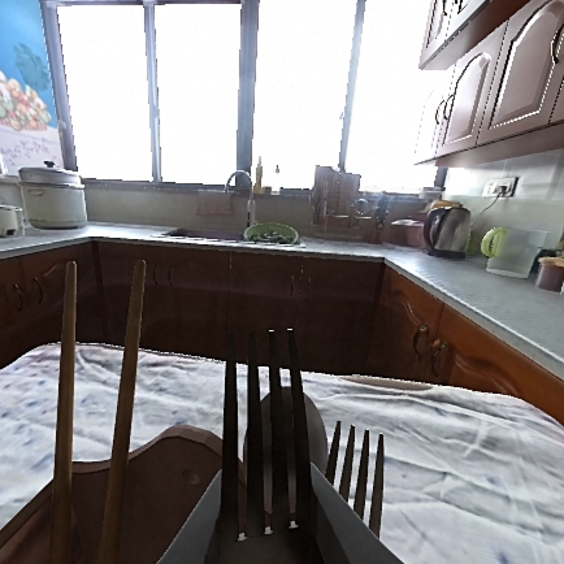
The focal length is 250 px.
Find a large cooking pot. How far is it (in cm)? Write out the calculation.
Pixel: (48, 203)
Opposite edges: (51, 161), (51, 231)
Apparent size = 231 - 161 = 70 px
Physical size: about 36.5 cm
Distance = focal length * physical size / apparent size = 250 * 36.5 / 70 = 130.4 cm
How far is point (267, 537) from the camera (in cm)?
5.8
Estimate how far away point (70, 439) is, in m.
0.115
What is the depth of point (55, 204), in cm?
128.0
